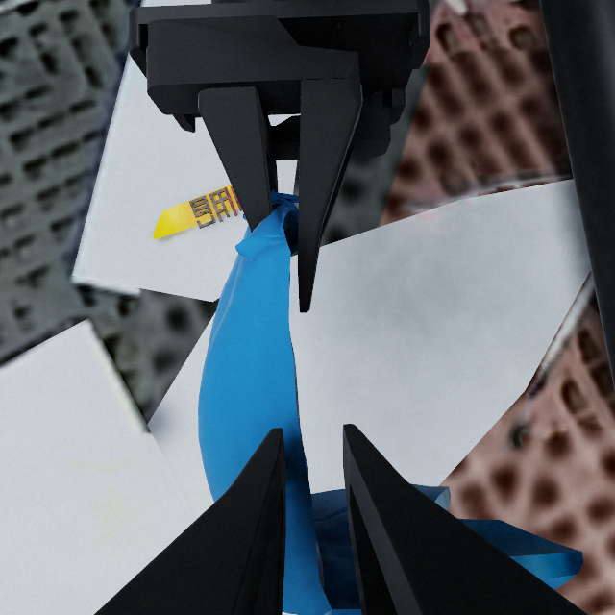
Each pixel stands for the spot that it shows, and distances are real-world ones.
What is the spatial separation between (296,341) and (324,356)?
2.7 centimetres

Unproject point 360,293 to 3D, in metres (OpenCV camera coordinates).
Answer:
(0.047, -0.012, 0.372)

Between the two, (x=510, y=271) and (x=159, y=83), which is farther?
(x=510, y=271)

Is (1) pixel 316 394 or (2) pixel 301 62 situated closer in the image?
(2) pixel 301 62

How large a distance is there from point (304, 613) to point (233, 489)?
0.06 m

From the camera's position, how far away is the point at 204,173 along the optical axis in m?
0.38

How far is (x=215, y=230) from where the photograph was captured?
1.245 feet

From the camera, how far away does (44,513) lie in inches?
13.93

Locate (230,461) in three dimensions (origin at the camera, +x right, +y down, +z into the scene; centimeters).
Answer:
(-2.4, 4.8, 13.3)

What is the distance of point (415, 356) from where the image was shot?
0.37 m

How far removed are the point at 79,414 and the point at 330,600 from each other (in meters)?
0.32

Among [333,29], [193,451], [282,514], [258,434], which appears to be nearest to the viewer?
[282,514]

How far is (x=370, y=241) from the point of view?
0.38 metres

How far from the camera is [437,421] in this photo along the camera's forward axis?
36.1cm

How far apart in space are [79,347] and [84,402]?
4.7 cm

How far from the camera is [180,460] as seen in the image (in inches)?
14.19

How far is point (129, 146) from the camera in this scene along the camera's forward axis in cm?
38.8
